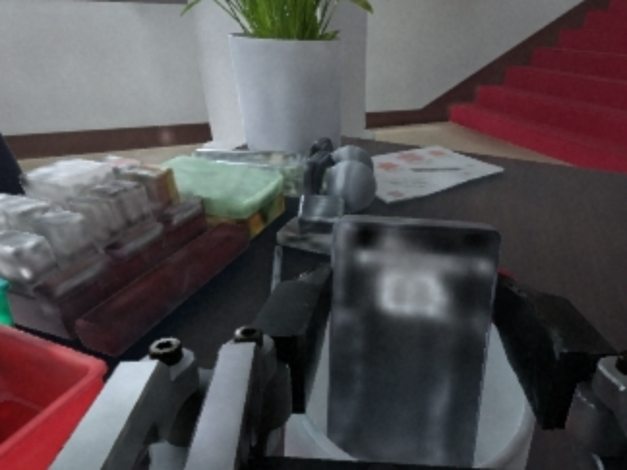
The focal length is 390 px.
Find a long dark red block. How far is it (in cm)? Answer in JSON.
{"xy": [180, 279], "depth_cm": 28.4}
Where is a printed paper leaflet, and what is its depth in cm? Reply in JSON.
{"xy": [407, 182], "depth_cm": 50.9}
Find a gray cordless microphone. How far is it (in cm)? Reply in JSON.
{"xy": [300, 184], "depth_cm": 42.0}
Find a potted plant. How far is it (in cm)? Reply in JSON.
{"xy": [302, 80], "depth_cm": 51.2}
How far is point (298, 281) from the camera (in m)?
0.107
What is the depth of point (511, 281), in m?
0.120
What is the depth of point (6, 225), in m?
0.254
